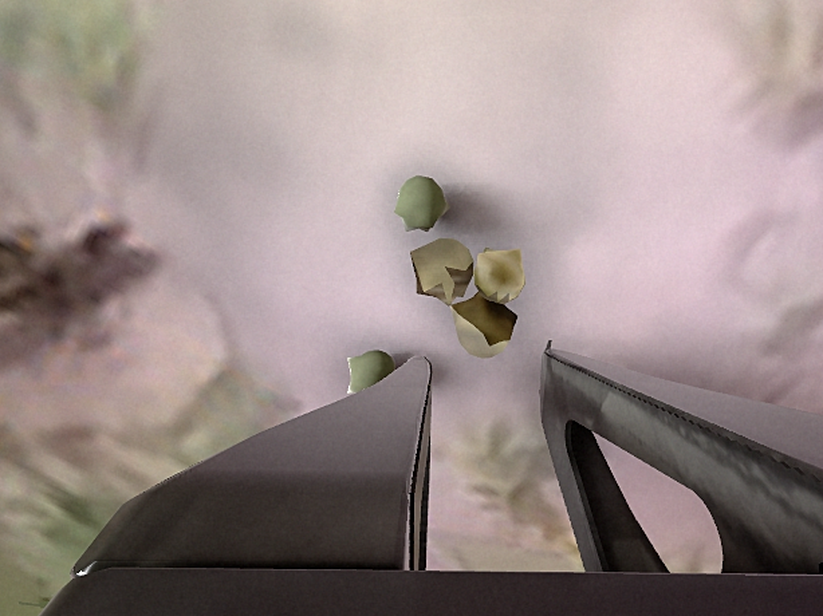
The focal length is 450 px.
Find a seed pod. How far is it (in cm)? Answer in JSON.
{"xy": [485, 320], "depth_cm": 10.4}
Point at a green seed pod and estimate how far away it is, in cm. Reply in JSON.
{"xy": [429, 205], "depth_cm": 9.6}
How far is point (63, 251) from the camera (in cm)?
11.1
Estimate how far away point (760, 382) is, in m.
0.123
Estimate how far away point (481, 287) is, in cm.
10.3
